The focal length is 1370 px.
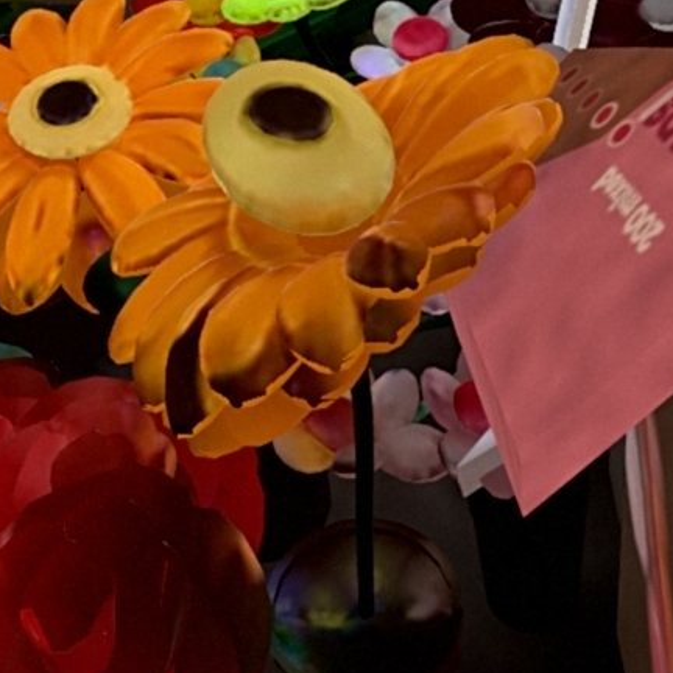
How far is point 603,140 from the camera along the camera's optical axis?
21.2 cm

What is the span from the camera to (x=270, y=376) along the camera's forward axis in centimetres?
20.3

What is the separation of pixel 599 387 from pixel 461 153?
0.163ft

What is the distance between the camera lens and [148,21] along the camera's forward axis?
333 mm

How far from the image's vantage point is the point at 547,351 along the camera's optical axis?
0.189 metres

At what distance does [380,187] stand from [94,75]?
127 mm

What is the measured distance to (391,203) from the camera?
22.8 centimetres

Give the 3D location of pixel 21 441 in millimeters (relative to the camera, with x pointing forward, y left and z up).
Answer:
(236, 55, -18)

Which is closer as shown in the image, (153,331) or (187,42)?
(153,331)

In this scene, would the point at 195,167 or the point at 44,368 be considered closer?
the point at 44,368

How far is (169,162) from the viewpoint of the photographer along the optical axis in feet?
0.980

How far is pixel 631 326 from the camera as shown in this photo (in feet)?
0.596

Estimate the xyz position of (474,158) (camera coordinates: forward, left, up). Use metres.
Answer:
(0.208, -0.021, 0.027)

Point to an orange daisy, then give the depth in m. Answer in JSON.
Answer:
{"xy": [299, 323], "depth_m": 0.203}

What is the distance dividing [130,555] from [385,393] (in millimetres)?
130

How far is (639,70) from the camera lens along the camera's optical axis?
0.222 metres

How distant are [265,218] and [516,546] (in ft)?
0.479
